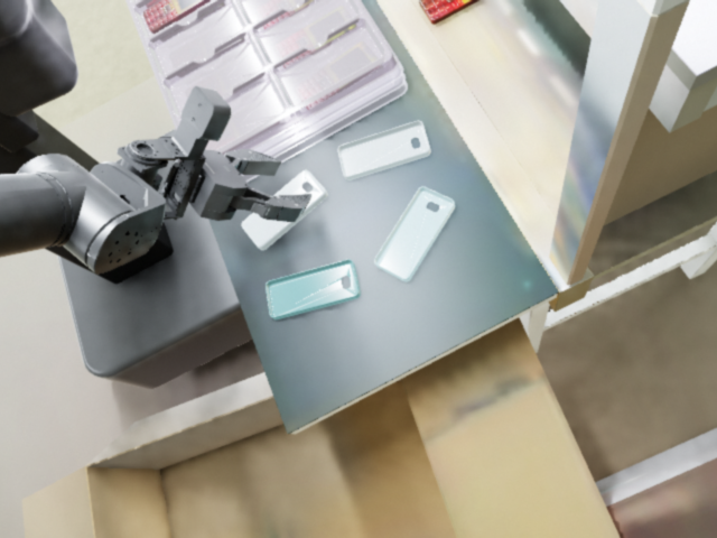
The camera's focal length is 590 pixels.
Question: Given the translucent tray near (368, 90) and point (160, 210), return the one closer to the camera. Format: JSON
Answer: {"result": "point (160, 210)"}

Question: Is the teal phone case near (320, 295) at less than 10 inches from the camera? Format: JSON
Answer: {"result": false}

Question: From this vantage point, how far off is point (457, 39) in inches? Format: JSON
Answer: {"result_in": 37}

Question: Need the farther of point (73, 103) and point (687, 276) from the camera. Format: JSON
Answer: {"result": "point (73, 103)"}

